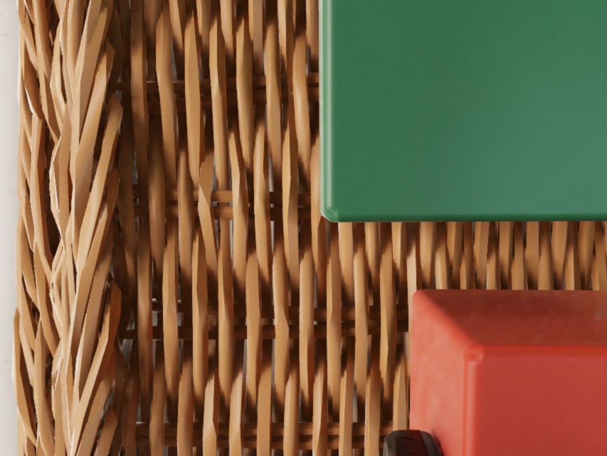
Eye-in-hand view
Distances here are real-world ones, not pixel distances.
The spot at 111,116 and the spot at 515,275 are 8.7 cm apart.
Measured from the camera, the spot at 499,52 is 10.8 cm away.
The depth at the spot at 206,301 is 16.5 cm.
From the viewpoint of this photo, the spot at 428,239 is 16.4 cm away.
